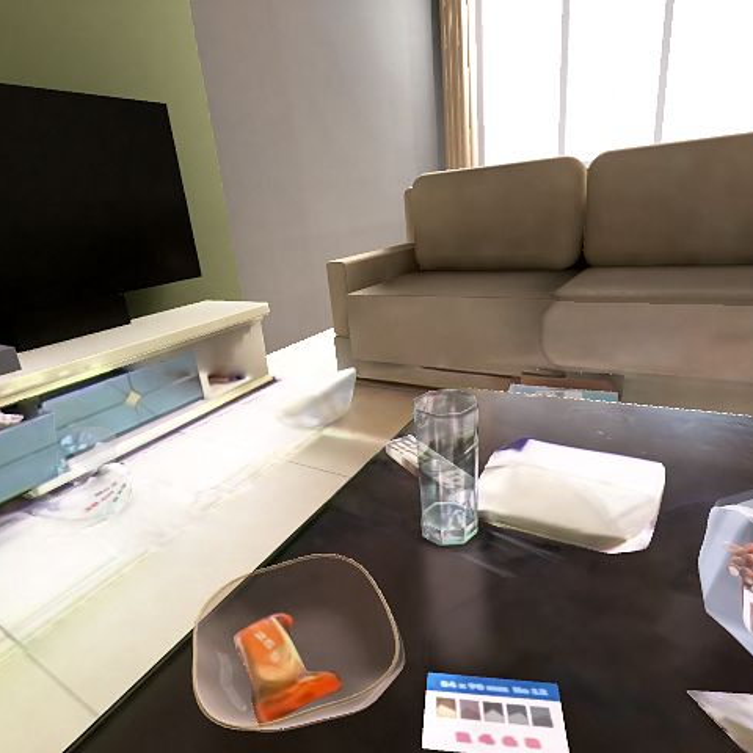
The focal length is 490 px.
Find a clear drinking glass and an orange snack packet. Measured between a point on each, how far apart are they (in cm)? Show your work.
Clear drinking glass: at (446, 438), depth ≈ 46.1 cm
Orange snack packet: at (286, 691), depth ≈ 34.2 cm
Difference across the image ≈ 20.6 cm
Depth difference = 46.1 − 34.2 = 11.9 cm
Total distance = √(difference across the image² + depth difference²) = √(20.6² + 11.9²) = 23.8 cm
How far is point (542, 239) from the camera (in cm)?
204.0
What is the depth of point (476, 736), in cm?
32.4
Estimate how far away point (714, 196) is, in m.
1.693
